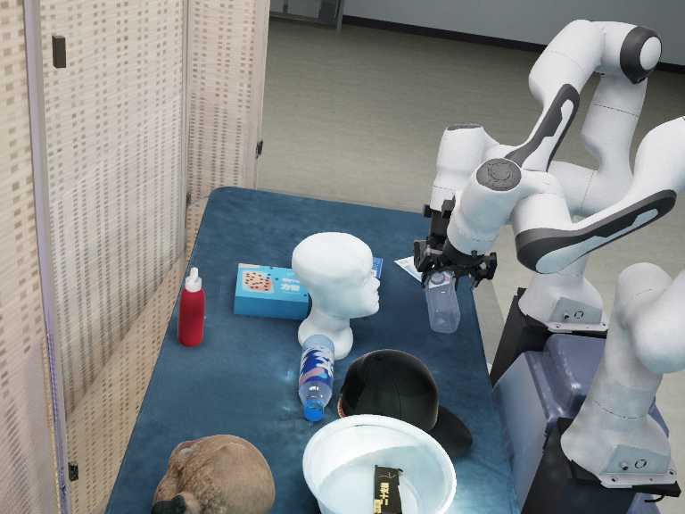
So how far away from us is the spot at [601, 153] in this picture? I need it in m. about 1.77 m
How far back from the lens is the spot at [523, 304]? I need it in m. about 1.98 m
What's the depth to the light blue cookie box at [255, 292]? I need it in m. about 1.80 m
